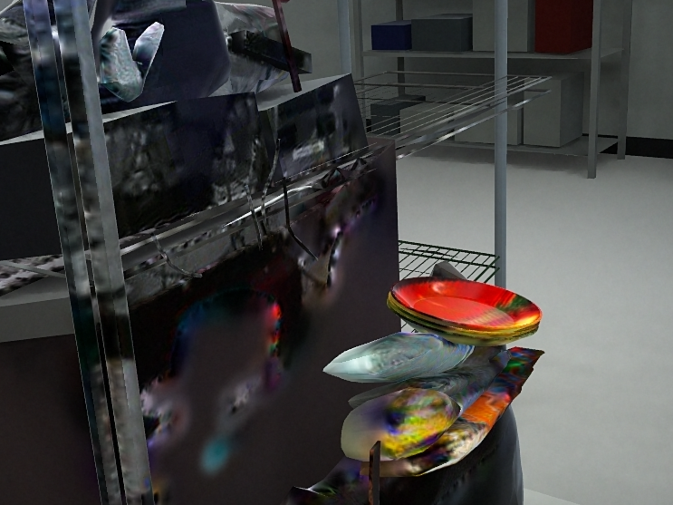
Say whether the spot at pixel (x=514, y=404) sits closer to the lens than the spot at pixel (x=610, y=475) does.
No.

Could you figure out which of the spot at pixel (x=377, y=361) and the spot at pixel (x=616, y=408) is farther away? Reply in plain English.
The spot at pixel (x=616, y=408) sits farther back.

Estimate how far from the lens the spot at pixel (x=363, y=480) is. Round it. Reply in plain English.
0.9 m from the camera.

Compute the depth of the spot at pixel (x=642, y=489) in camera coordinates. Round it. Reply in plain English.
Approximately 1.8 m.

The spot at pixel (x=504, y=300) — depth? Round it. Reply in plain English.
Maybe 0.9 m.

